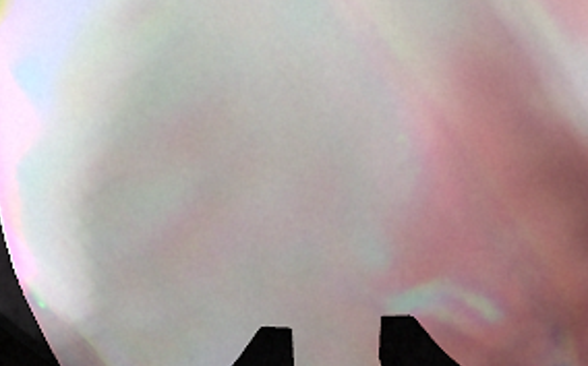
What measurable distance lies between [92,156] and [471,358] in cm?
8.0

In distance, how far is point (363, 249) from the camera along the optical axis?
0.266 ft

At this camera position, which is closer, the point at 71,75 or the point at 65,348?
the point at 71,75

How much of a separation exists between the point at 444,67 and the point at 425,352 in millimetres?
44

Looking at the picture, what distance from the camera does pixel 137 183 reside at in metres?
0.09

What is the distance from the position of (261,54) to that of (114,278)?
0.05 meters

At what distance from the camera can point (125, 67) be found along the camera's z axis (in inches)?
3.11

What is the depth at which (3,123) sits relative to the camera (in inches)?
3.51

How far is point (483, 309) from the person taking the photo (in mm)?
87

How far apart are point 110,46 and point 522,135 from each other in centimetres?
7.1

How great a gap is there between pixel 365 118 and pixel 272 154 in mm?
16

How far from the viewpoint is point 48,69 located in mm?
83

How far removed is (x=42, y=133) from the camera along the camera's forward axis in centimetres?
8.7

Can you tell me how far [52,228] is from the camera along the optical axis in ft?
0.31

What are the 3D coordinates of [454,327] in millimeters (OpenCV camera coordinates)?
(29, 26, 89)

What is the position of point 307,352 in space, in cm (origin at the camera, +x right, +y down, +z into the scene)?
(0.3, 3.1, 9.2)

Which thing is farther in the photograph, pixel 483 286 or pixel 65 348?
pixel 65 348

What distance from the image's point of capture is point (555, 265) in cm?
8.6

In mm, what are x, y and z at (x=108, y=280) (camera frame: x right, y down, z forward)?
(-36, 18, 95)

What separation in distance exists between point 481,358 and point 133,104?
8.0cm
